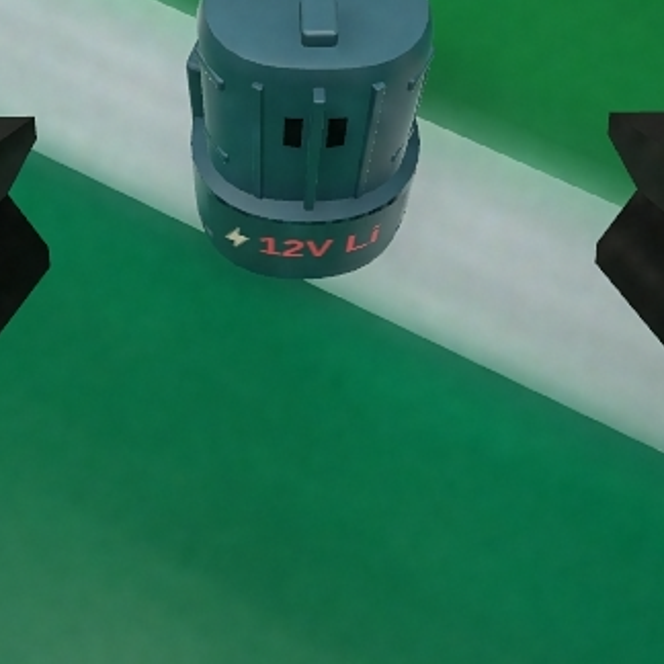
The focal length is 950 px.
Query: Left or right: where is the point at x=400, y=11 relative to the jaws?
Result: Right.
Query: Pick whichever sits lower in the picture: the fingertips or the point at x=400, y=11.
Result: The fingertips.
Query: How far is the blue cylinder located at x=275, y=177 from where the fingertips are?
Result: 3.8cm.
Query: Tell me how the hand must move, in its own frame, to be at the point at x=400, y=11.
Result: Right by 1.2cm, up by 2.0cm and forward by 2.1cm.
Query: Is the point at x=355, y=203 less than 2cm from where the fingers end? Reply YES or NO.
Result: NO.
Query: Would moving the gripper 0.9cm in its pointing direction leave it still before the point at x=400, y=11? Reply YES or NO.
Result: YES.
